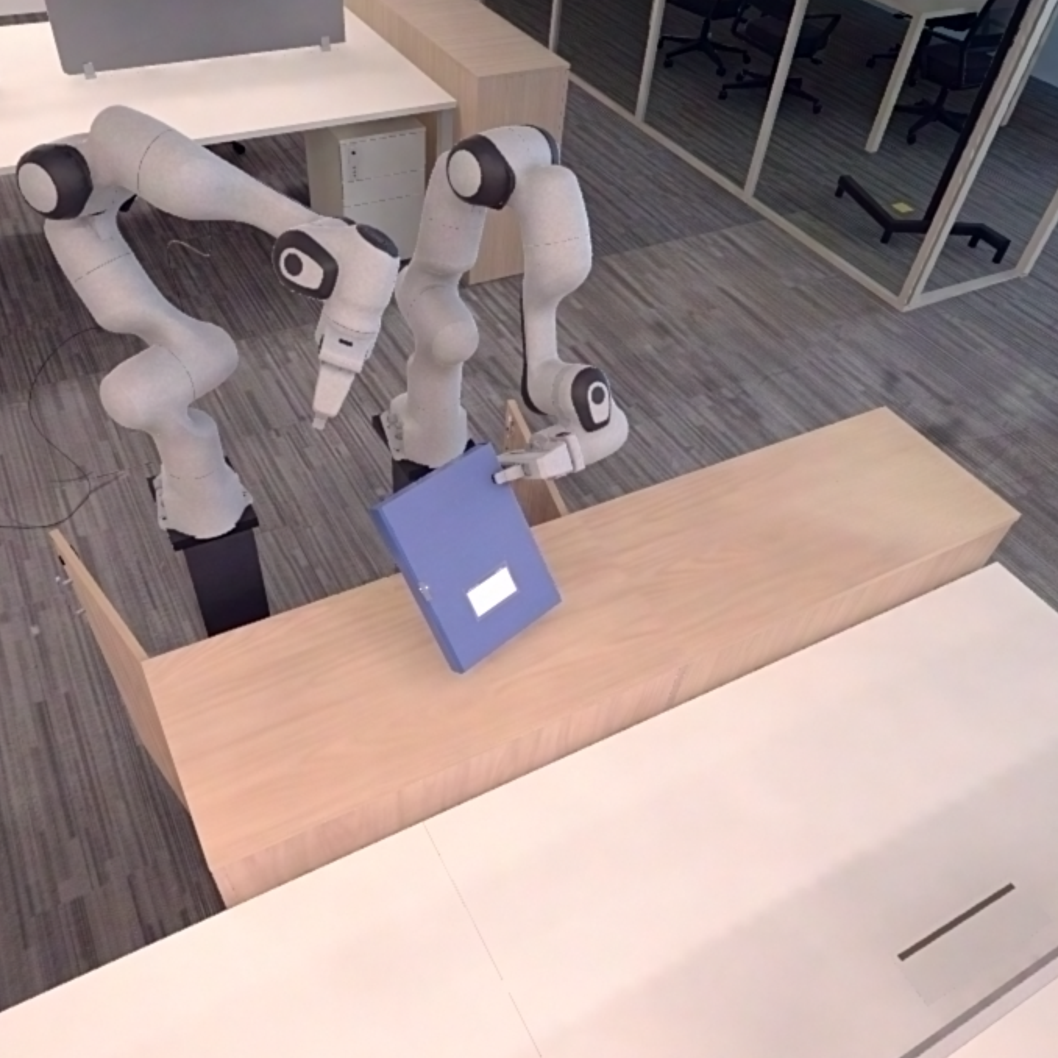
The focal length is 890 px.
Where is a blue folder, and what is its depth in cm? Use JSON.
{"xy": [482, 601], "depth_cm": 150.5}
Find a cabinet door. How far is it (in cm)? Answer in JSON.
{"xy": [130, 659], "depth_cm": 167.9}
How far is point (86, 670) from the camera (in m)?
2.598
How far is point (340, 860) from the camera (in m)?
1.497
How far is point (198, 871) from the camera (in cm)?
222.2
